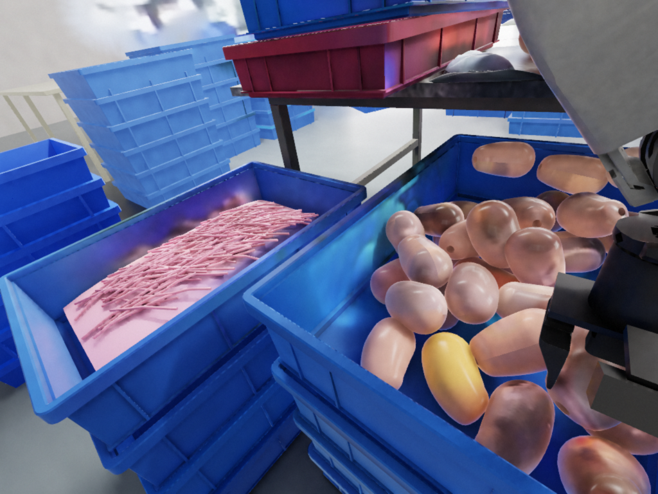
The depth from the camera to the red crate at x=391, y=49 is 46 centimetres.
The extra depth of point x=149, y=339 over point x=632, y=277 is 22 centimetres.
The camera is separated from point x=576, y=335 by 30 centimetres.
